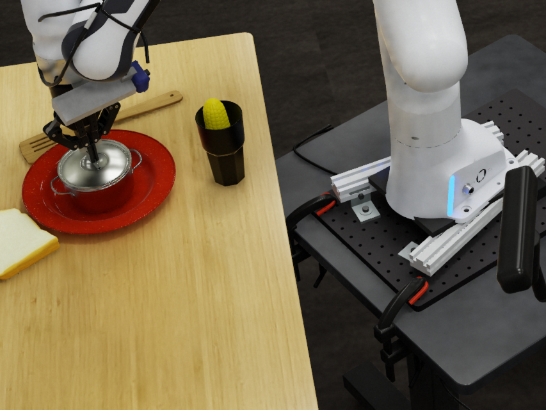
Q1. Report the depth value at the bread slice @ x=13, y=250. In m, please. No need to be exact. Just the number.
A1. 2.0

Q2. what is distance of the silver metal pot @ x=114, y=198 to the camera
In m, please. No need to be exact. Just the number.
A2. 2.1

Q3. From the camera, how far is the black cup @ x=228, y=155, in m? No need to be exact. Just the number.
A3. 2.1

